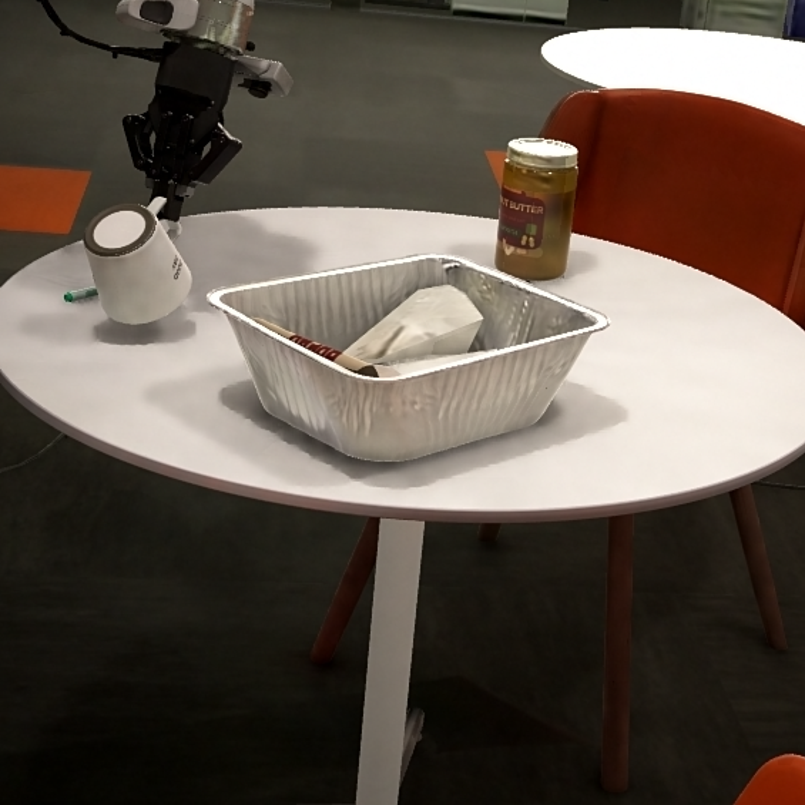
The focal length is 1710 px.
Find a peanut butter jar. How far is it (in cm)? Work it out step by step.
Location: (532, 248)
Edges: (529, 280), (540, 168)
Size in the image = sqrt((540 - 529)**2 + (280 - 168)**2) = 113 px
Physical size ~ 13.7 cm
Distance = focal length * physical size / size in the image = 1710 * 13.7 / 113 = 207.3 cm
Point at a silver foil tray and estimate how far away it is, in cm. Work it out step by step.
Location: (416, 403)
Edges: (253, 383), (609, 323)
Size in the image = sqrt((609 - 253)**2 + (383 - 323)**2) = 361 px
Physical size ~ 33.7 cm
Distance = focal length * physical size / size in the image = 1710 * 33.7 / 361 = 159.6 cm
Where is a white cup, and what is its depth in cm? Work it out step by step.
Location: (130, 267)
Edges: (122, 203), (156, 319)
Size in the image = sqrt((156 - 122)**2 + (319 - 203)**2) = 121 px
Physical size ~ 11.9 cm
Distance = focal length * physical size / size in the image = 1710 * 11.9 / 121 = 168.2 cm
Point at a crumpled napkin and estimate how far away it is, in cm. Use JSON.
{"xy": [403, 334], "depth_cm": 168.8}
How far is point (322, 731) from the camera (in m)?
2.446
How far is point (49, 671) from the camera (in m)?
2.509
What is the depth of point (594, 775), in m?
2.420
